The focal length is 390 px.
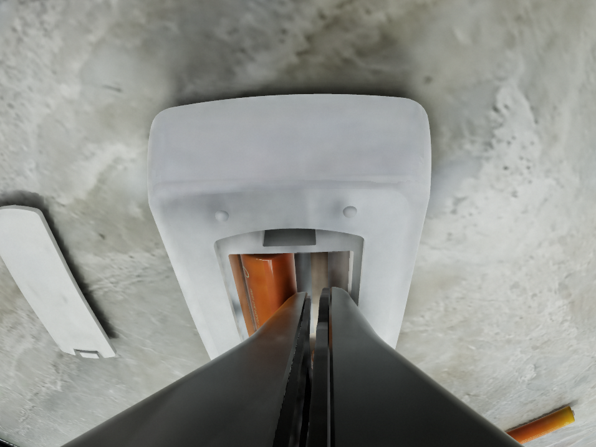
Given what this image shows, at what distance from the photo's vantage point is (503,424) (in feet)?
0.546

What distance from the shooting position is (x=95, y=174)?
0.081 metres

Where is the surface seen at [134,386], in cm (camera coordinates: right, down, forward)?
(-6.9, 6.6, 14.1)

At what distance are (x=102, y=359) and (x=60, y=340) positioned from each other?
2.1 cm

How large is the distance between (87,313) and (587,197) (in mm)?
146

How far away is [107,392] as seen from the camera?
0.480 ft

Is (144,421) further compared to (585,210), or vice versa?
(585,210)

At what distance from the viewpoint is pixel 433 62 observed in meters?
0.065

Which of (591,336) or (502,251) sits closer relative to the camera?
(502,251)

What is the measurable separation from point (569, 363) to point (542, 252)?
0.269 ft

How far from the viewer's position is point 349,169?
0.055 meters

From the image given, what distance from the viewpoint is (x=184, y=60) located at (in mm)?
66

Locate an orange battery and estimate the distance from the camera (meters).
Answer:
(525, 436), 0.163 meters

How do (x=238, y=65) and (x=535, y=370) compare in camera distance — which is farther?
(x=535, y=370)

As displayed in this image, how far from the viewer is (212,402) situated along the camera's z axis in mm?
30

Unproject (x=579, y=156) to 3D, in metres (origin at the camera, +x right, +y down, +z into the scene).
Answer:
(0.067, -0.017, 0.074)

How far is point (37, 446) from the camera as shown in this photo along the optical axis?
227 mm

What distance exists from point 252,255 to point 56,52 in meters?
0.059
